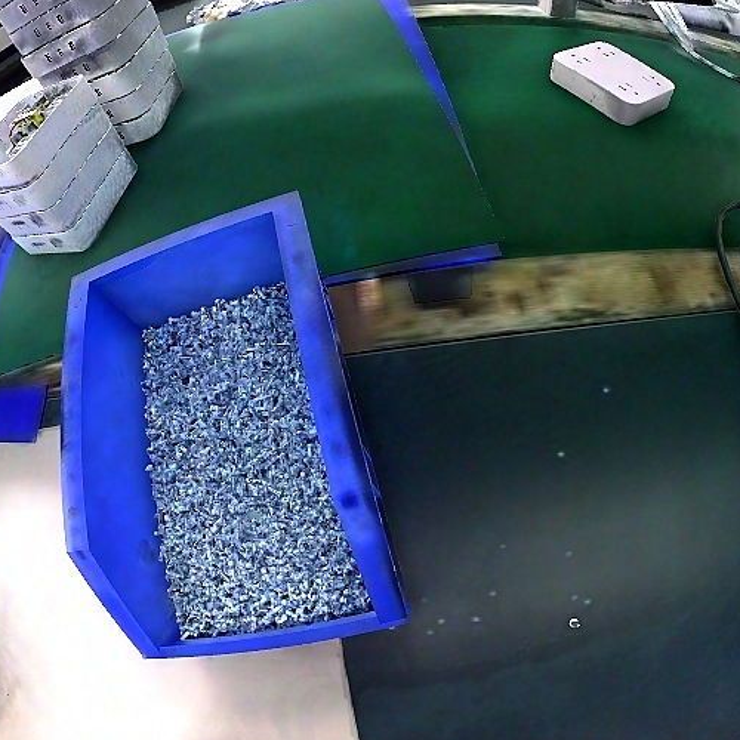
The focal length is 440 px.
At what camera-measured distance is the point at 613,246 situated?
24.7 centimetres

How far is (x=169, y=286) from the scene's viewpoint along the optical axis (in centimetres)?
19.2

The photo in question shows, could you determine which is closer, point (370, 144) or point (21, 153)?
point (21, 153)

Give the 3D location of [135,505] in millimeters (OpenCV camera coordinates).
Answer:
(-100, 58, 164)

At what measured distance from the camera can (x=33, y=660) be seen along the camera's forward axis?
169 mm

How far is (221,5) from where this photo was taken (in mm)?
433

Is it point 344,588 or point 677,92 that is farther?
point 677,92

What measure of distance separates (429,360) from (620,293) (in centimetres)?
11.8

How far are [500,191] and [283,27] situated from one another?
1.110ft

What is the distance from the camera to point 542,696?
15.0cm

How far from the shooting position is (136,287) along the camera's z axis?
0.609 feet

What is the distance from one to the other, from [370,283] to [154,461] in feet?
0.473

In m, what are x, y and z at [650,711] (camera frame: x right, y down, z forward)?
(0.136, 0.163, 0.137)

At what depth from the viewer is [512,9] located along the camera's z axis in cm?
36.9

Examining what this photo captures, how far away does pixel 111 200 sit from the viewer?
0.928 feet

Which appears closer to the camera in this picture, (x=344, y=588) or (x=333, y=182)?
(x=344, y=588)

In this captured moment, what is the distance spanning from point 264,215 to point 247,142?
172mm

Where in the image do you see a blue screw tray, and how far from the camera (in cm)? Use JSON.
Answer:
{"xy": [93, 486], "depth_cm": 14.0}
